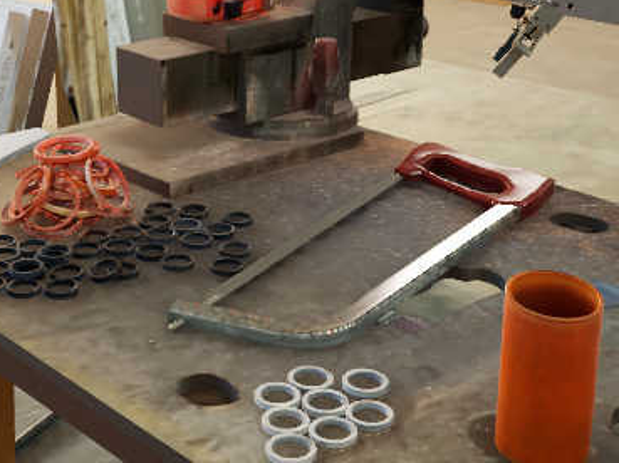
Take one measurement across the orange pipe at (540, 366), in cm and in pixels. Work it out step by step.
Real size ≈ 4.8 cm
Edge pixels: (500, 364), (596, 370)
Apparent size = √((596 - 500)² + (370 - 364)²) = 96 px
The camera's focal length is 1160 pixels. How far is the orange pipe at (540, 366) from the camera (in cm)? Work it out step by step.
Distance = focal length · real size / apparent size = 1160 · 4.8 / 96 = 58.0 cm
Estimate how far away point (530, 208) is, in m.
0.93
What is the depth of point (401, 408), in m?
0.66
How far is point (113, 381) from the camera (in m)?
0.69
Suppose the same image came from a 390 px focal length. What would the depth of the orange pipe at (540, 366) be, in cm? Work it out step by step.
Distance = focal length · real size / apparent size = 390 · 4.8 / 96 = 19.5 cm
